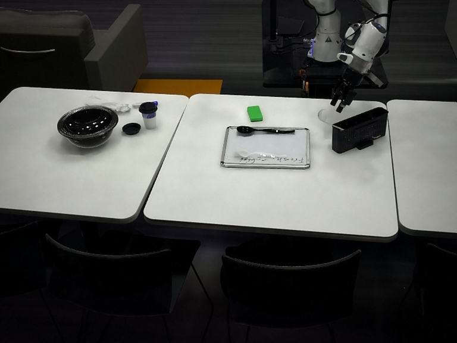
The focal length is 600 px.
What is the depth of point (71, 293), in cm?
215.6
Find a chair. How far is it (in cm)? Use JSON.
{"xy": [143, 269], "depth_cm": 199.5}
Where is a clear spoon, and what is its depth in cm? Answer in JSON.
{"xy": [242, 153], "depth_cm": 245.6}
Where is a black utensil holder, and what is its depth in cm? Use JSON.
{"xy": [354, 128], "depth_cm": 242.0}
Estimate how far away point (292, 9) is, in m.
3.588
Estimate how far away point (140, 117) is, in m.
2.748
